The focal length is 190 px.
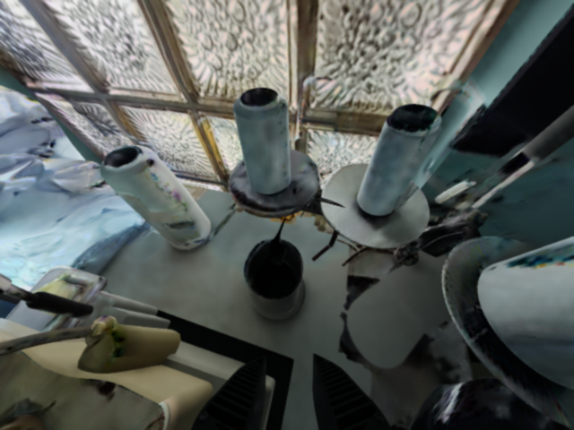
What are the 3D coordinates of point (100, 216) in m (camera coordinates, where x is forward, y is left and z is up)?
(0.309, 0.298, -0.002)

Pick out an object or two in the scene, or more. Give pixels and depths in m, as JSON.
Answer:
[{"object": "white thread cone", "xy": [152, 176], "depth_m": 0.219}, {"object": "dark container", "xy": [284, 284], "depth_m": 0.301}]

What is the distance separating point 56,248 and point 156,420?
0.31 m

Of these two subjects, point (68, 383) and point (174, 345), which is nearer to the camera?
point (68, 383)

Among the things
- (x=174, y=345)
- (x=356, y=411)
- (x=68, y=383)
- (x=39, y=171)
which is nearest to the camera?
(x=356, y=411)

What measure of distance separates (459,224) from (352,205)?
0.11 meters

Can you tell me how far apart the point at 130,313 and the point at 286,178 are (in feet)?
0.74

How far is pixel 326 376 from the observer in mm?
104

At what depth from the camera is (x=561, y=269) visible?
0.10 m

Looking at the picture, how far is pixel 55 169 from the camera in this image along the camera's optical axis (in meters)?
0.27

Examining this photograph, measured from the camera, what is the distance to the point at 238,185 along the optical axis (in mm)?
254

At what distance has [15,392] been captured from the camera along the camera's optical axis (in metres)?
0.11

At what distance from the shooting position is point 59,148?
0.37m

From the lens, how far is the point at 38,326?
0.652 ft

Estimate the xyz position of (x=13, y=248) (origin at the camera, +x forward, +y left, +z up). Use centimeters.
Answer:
(23.6, 33.5, -4.1)

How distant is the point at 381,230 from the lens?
20.9 cm

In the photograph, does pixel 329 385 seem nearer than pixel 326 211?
Yes

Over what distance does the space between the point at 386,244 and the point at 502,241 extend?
0.09 metres
